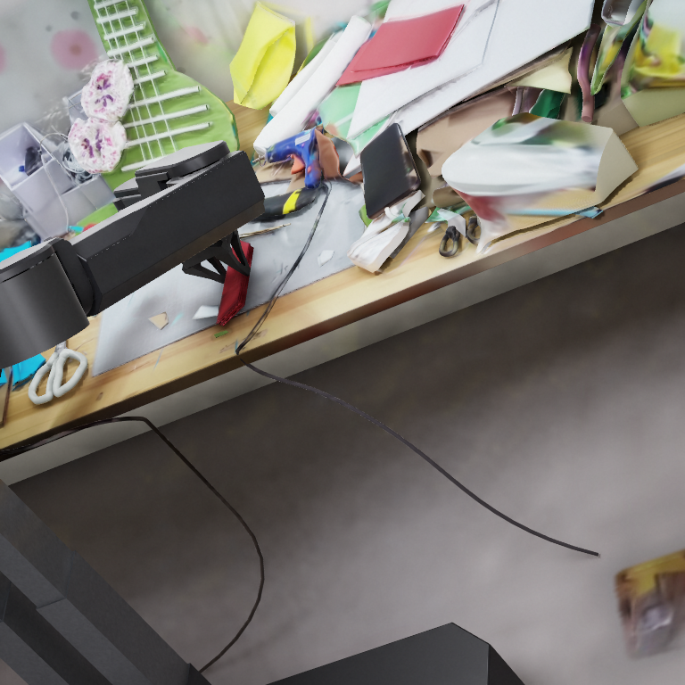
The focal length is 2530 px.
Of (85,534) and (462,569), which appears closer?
(462,569)

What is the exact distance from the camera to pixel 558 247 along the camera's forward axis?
428.3 centimetres

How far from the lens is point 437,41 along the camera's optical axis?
3476 mm

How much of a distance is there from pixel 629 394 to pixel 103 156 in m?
0.937

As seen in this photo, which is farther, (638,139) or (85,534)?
(85,534)

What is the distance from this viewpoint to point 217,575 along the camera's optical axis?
4277 millimetres

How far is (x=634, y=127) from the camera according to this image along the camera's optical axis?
3260 millimetres

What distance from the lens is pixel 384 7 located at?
372.2 cm

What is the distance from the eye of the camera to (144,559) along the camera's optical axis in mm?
4416

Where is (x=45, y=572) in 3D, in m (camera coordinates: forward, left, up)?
(2.975, 0.350, -0.270)

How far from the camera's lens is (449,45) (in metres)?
3.457

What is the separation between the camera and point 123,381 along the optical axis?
3.513 meters

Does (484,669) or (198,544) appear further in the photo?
(198,544)

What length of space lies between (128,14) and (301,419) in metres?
1.007

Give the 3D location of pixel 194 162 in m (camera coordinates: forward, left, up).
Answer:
(3.091, 0.181, 0.220)

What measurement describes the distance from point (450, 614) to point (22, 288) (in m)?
1.301

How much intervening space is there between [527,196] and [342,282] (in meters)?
0.320

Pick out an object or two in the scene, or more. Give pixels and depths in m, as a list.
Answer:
- blue hot glue gun (307,160): 3.579 m
- black cable (193,469): 3.578 m
- translucent white packaging (561,179): 3.174 m
- large grey handled scissors (52,386): 3.581 m
- white sheet (475,38): 3.426 m
